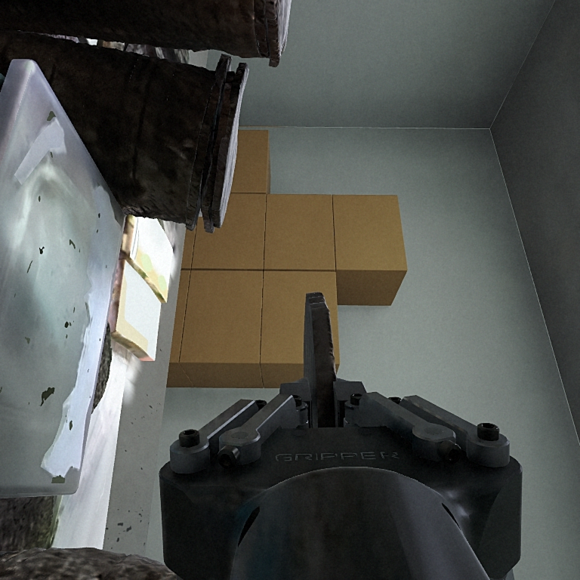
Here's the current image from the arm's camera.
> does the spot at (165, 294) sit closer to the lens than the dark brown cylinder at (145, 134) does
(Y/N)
N
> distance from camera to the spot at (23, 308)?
~35.6 centimetres
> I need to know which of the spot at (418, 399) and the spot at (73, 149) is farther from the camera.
the spot at (73, 149)
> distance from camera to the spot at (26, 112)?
~35.5 centimetres
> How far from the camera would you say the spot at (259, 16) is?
~43.3 centimetres
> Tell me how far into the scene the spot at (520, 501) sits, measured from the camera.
~11.2 centimetres
